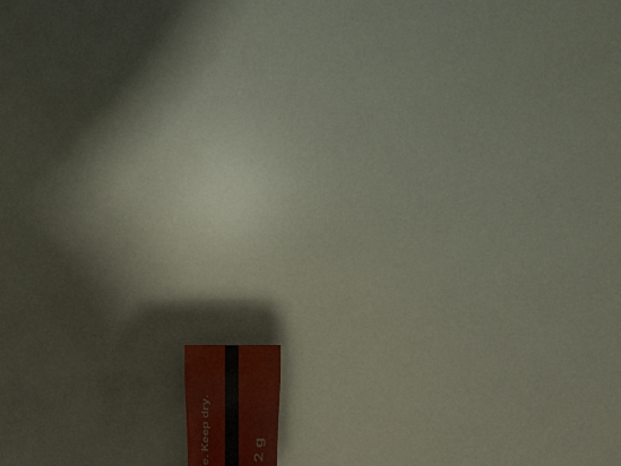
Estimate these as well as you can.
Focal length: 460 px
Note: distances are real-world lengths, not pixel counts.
[INFO] pixel [0, 348] to pixel [161, 394] straight line: 5.9 centimetres
[INFO] camera depth of pixel [0, 348]: 13.9 centimetres
[INFO] closer to camera (pixel [410, 103] vs pixel [161, 394]): pixel [161, 394]
[INFO] lens-to-pixel [265, 87] distance: 16.5 centimetres
[INFO] viewer distance to pixel [84, 442]: 14.3 centimetres
